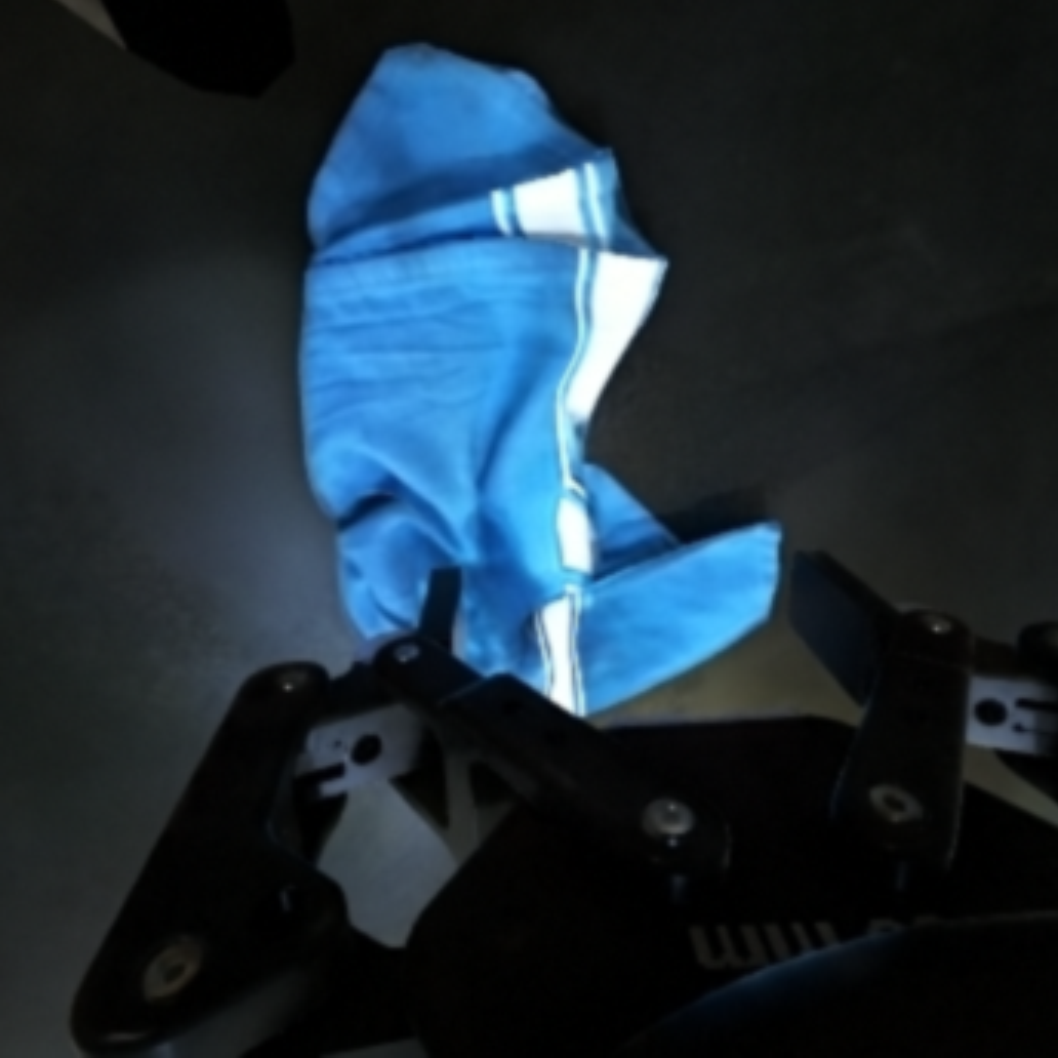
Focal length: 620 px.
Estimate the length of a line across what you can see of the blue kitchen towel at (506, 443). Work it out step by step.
Real size ≈ 30.0 cm
Opposite edges: (357, 96), (617, 700)
Size in the image = sqrt((617 - 357)^2 + (700 - 96)^2) = 658 px
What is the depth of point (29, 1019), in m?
0.38
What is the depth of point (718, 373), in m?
0.30
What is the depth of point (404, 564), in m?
0.27
